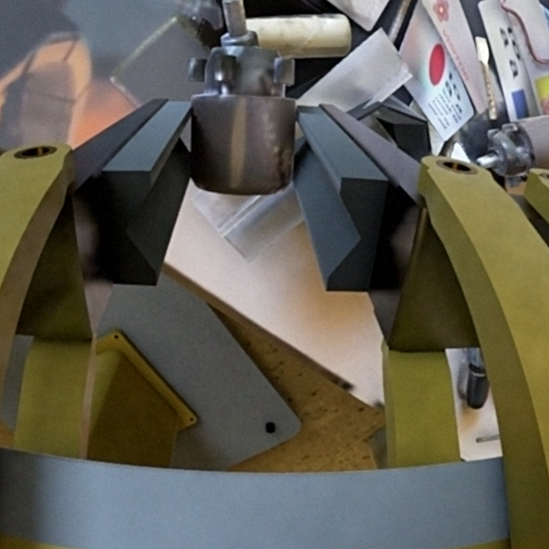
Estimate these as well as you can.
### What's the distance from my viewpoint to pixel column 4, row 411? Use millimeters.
About 656 millimeters

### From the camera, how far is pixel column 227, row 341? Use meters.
About 0.631 meters

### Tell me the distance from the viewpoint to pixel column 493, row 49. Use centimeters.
About 18.2 centimeters

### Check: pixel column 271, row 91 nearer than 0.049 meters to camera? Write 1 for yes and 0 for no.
0

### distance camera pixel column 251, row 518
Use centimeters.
About 1.9 centimeters

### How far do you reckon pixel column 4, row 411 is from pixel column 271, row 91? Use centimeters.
About 76.9 centimeters

